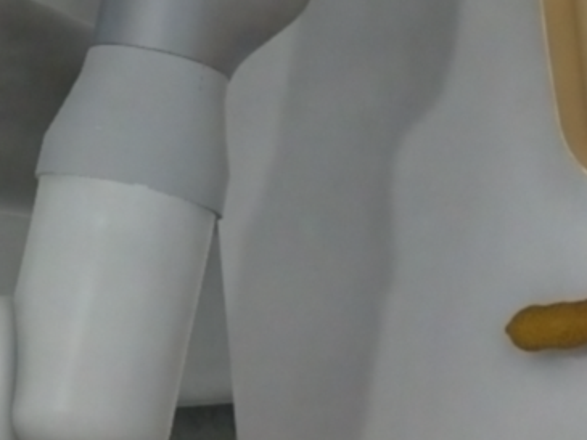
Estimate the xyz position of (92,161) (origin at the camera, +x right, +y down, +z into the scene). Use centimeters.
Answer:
(-9.4, -2.7, 83.9)

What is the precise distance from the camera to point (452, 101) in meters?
1.13

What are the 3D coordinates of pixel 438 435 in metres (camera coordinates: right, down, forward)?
(0.091, 0.136, 1.121)

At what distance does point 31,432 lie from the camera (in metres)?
0.83

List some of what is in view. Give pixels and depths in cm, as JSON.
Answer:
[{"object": "tan animal toy", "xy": [526, 323], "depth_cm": 105.3}]

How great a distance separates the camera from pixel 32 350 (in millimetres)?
836

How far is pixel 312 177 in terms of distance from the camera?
1.17 m

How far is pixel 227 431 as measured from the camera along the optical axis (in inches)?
77.70

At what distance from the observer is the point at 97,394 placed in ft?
2.71

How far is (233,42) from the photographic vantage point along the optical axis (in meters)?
0.88

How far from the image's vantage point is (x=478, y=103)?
112.8 centimetres
